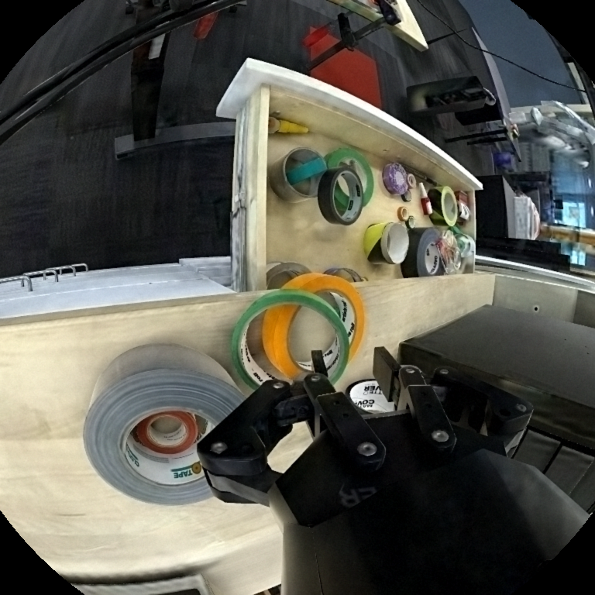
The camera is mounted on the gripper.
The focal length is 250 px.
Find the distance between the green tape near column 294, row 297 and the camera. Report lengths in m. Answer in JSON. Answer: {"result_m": 0.178}
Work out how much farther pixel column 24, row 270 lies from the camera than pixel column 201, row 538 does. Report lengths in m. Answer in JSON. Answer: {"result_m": 0.358}
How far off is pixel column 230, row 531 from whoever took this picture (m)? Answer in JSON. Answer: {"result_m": 0.243}
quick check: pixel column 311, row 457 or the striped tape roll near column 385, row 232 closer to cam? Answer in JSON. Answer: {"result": "pixel column 311, row 457"}
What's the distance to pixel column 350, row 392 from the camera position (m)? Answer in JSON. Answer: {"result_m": 0.285}
